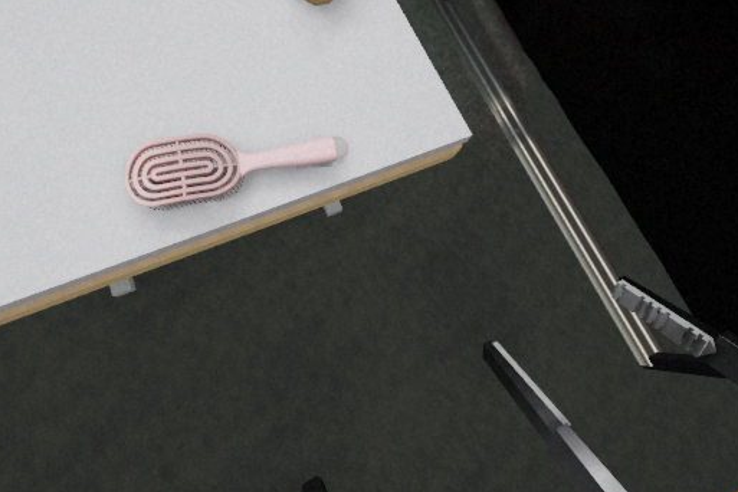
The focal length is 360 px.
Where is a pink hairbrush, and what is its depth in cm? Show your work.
Position in the image: (282, 158)
Endpoints: (123, 180), (346, 143)
Span in the image = sqrt((346 - 123)**2 + (180 - 143)**2) = 226 px
Physical span ~ 23.6 cm
Depth = focal length * physical span / span in the image = 360 * 23.6 / 226 = 37.6 cm
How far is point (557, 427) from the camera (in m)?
0.141
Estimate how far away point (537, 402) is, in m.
0.150
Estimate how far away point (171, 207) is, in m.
0.381
